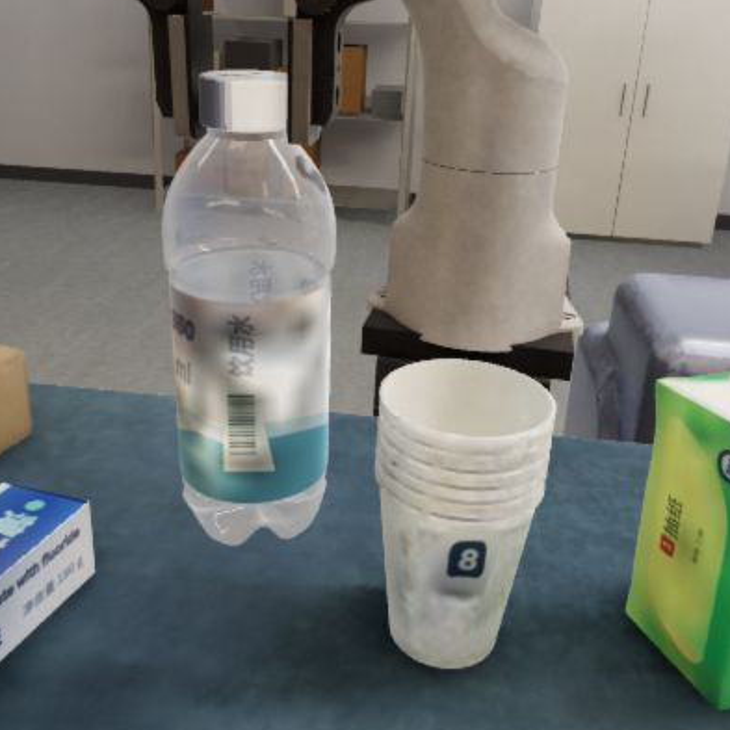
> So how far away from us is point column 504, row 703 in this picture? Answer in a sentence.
Along the camera's viewing axis, point column 504, row 703 is 0.350 m out.
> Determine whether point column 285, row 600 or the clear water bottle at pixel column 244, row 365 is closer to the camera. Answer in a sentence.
Of point column 285, row 600 and the clear water bottle at pixel column 244, row 365, nearest the camera position is the clear water bottle at pixel column 244, row 365.
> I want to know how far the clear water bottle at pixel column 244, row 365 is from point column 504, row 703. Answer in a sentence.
The distance of the clear water bottle at pixel column 244, row 365 from point column 504, row 703 is about 0.195 m.
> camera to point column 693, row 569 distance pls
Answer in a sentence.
Point column 693, row 569 has a depth from the camera of 0.351 m.
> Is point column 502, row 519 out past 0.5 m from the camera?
no
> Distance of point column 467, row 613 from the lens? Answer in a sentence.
The estimated depth of point column 467, row 613 from the camera is 0.348 m.
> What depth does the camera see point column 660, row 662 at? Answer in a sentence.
From where the picture was taken, point column 660, row 662 is about 0.375 m away.
